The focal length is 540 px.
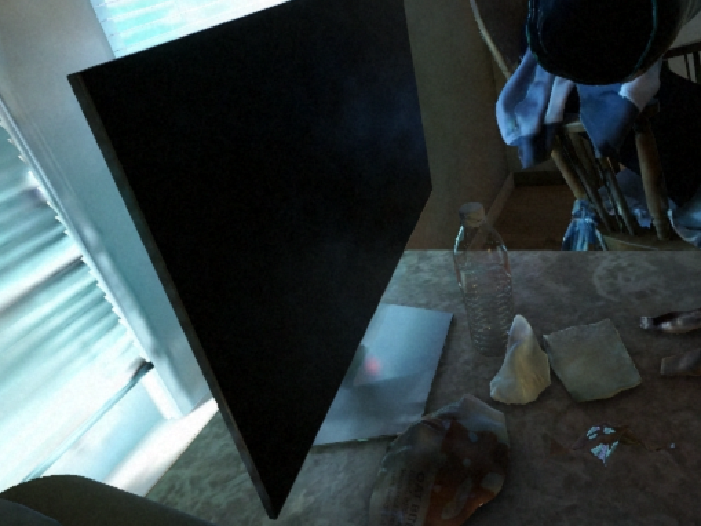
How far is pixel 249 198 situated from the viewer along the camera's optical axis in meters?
0.403

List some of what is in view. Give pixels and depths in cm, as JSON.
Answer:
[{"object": "clear water bottle", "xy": [488, 285], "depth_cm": 60.6}, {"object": "black flat tv", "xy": [267, 167], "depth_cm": 42.6}, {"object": "snack wrapper", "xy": [444, 485], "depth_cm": 52.0}]

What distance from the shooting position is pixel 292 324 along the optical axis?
1.516 feet

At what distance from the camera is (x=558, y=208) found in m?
2.022

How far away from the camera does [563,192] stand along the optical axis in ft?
6.957

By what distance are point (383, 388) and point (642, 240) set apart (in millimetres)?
707

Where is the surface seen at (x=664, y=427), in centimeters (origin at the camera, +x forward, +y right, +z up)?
(52.0, 30.7, -16.1)

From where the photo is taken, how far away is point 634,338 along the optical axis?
628mm

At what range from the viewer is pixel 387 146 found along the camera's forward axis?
0.695m

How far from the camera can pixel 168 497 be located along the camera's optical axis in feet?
2.079

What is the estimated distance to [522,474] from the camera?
0.524m

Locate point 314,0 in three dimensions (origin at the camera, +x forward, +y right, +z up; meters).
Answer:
(0.503, -0.034, 0.249)

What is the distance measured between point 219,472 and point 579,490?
394 millimetres

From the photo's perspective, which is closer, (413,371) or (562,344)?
(562,344)

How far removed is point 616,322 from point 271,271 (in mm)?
458

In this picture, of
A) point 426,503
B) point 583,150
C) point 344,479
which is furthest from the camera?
point 583,150

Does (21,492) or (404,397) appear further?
(404,397)

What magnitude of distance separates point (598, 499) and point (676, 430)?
0.363ft
